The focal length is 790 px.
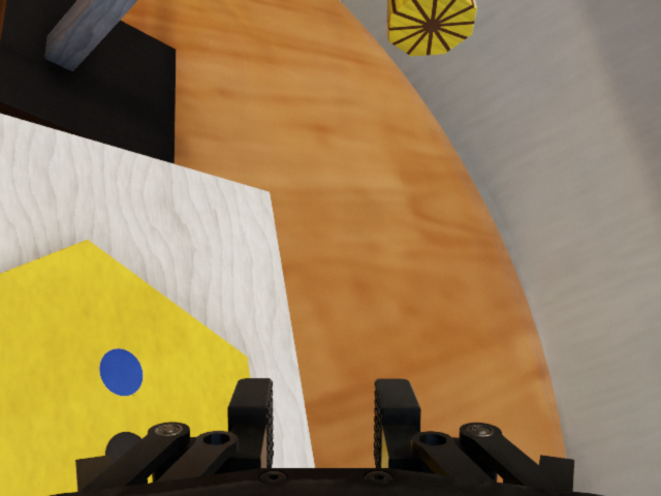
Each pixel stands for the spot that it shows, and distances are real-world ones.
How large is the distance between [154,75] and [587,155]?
1.189 ft

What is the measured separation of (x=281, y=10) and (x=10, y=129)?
0.327 meters

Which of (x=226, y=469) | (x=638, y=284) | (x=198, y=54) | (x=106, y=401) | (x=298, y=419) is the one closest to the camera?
(x=226, y=469)

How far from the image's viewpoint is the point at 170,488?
115 mm

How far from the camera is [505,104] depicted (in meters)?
0.679

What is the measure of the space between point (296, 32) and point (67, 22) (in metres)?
0.219

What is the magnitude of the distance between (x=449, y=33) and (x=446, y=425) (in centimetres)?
27.8

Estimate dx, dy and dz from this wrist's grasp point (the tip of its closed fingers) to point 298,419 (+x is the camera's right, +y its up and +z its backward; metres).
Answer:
(-0.009, -0.021, -0.101)

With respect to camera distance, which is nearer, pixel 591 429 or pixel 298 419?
pixel 298 419

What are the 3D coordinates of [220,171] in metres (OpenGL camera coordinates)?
(-0.059, 0.041, -0.423)

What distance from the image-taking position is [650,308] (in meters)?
0.559

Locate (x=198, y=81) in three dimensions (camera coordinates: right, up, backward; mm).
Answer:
(-74, 94, -441)

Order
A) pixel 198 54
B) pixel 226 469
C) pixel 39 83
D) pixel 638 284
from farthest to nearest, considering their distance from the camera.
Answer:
pixel 638 284
pixel 198 54
pixel 39 83
pixel 226 469

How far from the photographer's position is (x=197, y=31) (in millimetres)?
458

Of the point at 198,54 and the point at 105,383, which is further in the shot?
the point at 198,54

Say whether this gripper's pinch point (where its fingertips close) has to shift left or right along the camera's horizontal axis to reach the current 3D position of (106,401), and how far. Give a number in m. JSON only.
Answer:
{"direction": "left", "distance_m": 0.060}

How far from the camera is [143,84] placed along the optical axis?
1.278 feet

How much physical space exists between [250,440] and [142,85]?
27.9 centimetres

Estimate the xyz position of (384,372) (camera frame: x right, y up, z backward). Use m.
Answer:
(0.031, -0.071, -0.452)

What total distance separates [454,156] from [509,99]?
0.304 feet

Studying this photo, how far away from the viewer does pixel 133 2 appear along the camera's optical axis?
328mm

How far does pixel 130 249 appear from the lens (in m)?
0.250

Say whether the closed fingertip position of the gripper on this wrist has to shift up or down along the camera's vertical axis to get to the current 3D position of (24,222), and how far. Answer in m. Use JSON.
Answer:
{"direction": "up", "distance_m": 0.045}

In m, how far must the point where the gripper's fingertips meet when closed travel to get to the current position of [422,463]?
0.034

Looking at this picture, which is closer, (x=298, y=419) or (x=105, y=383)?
(x=105, y=383)

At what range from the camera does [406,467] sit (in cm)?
14.1

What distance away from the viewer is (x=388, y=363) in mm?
458
